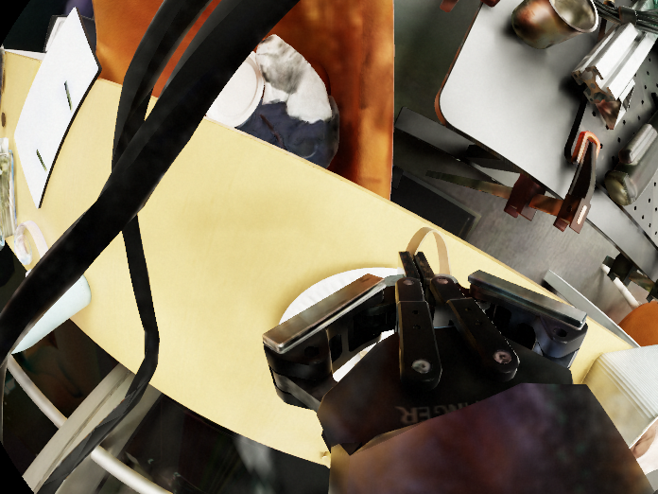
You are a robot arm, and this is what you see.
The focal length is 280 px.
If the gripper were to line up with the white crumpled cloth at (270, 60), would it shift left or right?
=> left
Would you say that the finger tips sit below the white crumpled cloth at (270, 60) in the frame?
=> yes
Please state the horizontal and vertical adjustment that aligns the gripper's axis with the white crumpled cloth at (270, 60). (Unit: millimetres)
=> left 186 / up 224
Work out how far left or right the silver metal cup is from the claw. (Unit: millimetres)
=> right 127
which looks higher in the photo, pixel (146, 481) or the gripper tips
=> the gripper tips
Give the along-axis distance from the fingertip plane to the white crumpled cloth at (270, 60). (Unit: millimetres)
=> 324
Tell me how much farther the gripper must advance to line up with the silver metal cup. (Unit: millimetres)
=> 68
